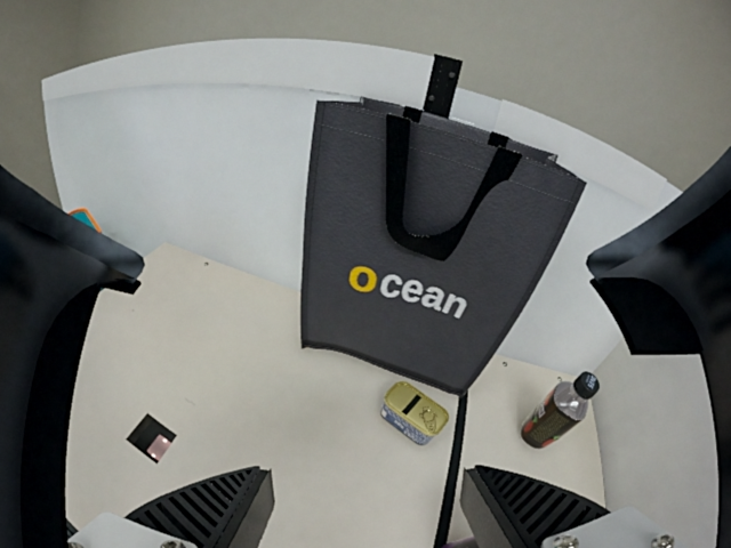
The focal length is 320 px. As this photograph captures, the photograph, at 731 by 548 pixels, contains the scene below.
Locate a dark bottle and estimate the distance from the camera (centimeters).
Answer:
[555, 417], 37.2 centimeters

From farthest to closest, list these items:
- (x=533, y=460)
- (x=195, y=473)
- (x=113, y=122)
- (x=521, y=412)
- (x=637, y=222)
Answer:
(x=113, y=122) → (x=521, y=412) → (x=533, y=460) → (x=637, y=222) → (x=195, y=473)

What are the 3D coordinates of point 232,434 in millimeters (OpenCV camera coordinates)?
(-190, 230, 383)

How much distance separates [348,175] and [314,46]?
0.773ft

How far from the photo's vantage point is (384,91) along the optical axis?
0.393m

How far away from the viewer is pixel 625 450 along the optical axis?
1.158 feet

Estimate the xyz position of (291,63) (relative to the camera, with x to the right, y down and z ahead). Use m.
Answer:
(-0.113, -0.322, 0.398)

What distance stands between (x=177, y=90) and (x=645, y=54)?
1.586 metres

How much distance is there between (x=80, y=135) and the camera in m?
0.598

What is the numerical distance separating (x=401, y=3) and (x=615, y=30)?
2.830ft

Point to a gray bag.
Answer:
(451,216)

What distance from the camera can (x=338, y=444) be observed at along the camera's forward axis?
406 millimetres

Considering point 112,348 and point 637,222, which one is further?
point 112,348

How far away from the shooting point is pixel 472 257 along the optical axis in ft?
1.113

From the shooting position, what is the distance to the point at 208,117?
48.5cm

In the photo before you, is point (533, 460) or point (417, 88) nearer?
point (417, 88)

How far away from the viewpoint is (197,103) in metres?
0.474

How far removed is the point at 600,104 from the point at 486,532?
141.4 centimetres

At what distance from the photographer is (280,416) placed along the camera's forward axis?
1.395 ft
